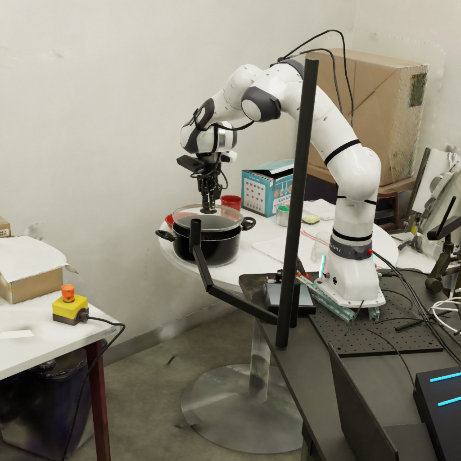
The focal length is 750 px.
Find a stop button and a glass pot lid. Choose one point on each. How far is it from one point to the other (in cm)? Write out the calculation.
Stop button: pixel (70, 306), depth ≈ 215.9 cm
Glass pot lid: pixel (221, 218), depth ≈ 257.6 cm
Difference across the image ≈ 50.0 cm
Depth difference = 257.6 - 215.9 = 41.7 cm
Total distance = sqrt(difference across the image^2 + depth difference^2) = sqrt(50.0^2 + 41.7^2) = 65.1 cm
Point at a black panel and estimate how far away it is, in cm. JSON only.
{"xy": [358, 417], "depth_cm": 141.1}
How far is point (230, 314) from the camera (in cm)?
384.6
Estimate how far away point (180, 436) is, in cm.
291.7
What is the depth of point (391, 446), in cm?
122.5
